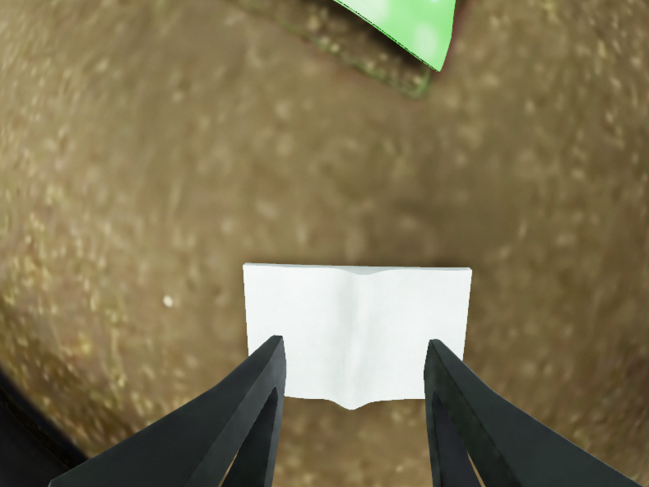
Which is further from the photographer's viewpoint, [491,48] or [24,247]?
[24,247]

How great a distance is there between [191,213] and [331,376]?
74 mm

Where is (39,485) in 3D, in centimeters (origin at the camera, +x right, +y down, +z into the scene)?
(-13.4, 11.1, 12.1)

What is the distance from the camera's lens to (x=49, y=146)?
0.426ft

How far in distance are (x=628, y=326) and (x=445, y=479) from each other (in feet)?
0.354

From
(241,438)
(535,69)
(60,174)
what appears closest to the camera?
(241,438)

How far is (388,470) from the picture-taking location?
14.5cm

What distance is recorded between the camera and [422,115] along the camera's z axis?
11.6 cm

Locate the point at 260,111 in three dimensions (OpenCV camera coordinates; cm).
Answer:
(-2.1, -4.3, 12.1)

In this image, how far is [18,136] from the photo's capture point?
13.0cm

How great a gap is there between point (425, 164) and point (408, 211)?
16 millimetres

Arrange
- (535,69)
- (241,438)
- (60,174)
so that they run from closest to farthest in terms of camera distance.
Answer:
(241,438), (535,69), (60,174)

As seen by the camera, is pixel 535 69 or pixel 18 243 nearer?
pixel 535 69

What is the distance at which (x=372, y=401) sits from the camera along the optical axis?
13.2 centimetres

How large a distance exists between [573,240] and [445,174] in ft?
0.180

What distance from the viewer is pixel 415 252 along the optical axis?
125 mm

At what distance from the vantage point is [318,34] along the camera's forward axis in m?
0.114

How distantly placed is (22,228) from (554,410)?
0.803ft

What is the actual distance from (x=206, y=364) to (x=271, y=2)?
0.133 m

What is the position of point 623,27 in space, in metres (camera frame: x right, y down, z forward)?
(0.113, -0.083, 0.101)

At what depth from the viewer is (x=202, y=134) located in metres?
0.124

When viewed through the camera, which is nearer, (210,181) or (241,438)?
(241,438)

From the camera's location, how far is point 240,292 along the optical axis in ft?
0.438
